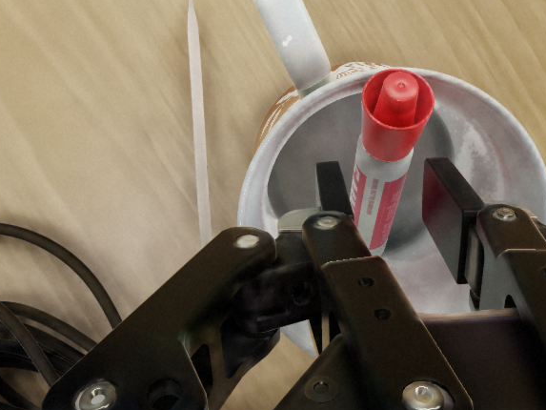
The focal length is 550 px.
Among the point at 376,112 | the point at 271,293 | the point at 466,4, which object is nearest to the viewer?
the point at 271,293

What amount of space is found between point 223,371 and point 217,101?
15.1 centimetres

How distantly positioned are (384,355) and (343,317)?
1.2cm

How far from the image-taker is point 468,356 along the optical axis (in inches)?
3.58

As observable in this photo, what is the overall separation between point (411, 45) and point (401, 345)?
0.179 m

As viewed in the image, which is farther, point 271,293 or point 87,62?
point 87,62

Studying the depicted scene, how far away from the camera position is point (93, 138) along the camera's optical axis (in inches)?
9.73

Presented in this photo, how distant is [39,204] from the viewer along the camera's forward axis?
0.256 m

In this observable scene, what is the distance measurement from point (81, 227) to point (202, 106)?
8.6cm

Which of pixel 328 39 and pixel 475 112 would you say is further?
pixel 328 39

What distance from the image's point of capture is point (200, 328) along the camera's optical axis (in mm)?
103

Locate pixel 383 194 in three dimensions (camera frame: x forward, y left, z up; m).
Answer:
(0.176, -0.035, 0.003)

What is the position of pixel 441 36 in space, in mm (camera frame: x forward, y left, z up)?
(232, -74, 73)

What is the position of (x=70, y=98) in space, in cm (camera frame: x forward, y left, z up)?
(24.2, 8.9, 4.7)

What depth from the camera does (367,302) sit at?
9.4cm

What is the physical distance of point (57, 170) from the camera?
0.825 ft

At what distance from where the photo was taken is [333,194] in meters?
0.146

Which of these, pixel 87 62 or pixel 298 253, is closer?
pixel 298 253

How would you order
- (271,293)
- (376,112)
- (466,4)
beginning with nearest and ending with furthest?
(271,293) → (376,112) → (466,4)

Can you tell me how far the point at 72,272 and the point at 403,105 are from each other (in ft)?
0.624

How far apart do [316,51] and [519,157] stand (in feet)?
0.219

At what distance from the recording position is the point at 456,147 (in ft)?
0.721

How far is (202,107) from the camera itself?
0.730 feet
